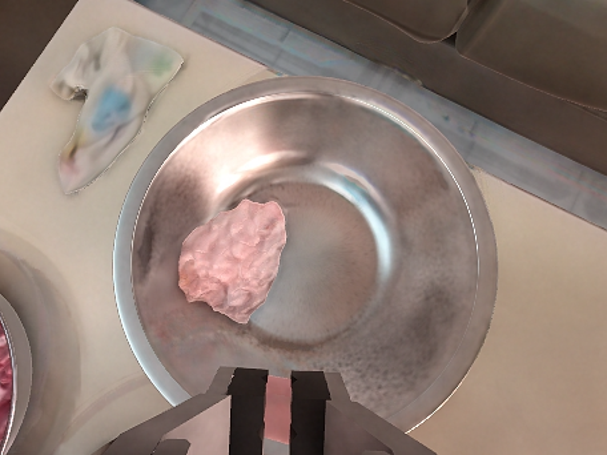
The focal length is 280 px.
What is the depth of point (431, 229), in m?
0.24
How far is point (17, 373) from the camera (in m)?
0.24
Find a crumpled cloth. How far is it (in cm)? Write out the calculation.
Pixel: (144, 67)
Opposite edges: (57, 170), (139, 37)
Size in the image = sqrt((139 - 57)^2 + (170 - 37)^2) = 156 px
Real size ≈ 17.5 cm
Depth = focal length * real size / size in the image = 280 * 17.5 / 156 = 31.4 cm
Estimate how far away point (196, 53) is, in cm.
32.1
